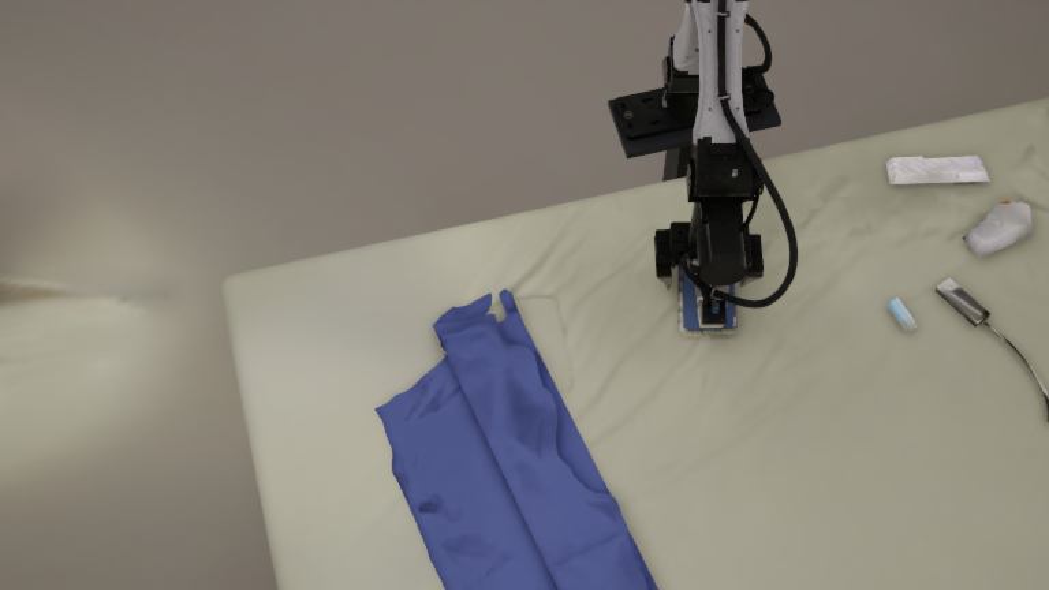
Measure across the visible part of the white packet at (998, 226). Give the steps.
Actual size: about 9.8 cm
Edges: (966, 243), (1030, 210)
Size in pixels = sqrt((1030 - 966)^2 + (243 - 210)^2) = 72 px
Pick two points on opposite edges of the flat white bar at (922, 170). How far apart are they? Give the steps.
Actual size: about 13.1 cm
Edges: (888, 171), (984, 169)
Size in pixels = sqrt((984 - 888)^2 + (171 - 169)^2) = 96 px
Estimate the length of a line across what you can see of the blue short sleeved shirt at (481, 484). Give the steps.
Actual size: about 23.4 cm
Edges: (413, 518), (580, 435)
Size in pixels = sqrt((580 - 413)^2 + (518 - 435)^2) = 186 px
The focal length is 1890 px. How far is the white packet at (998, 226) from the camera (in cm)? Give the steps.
Depth = focal length * actual size / size in pixels = 1890 * 9.8 / 72 = 257.2 cm
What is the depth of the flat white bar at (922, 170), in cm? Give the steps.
Depth = focal length * actual size / size in pixels = 1890 * 13.1 / 96 = 257.9 cm
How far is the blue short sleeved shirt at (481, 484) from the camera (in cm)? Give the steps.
Depth = focal length * actual size / size in pixels = 1890 * 23.4 / 186 = 237.8 cm
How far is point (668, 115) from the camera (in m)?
2.627
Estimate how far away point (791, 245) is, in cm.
224.0
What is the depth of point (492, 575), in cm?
228.9
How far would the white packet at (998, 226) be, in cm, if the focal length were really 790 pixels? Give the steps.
Depth = focal length * actual size / size in pixels = 790 * 9.8 / 72 = 107.5 cm
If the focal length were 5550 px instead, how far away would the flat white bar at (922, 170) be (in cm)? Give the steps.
Depth = focal length * actual size / size in pixels = 5550 * 13.1 / 96 = 757.3 cm
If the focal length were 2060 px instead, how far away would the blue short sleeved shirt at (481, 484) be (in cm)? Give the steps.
Depth = focal length * actual size / size in pixels = 2060 * 23.4 / 186 = 259.2 cm
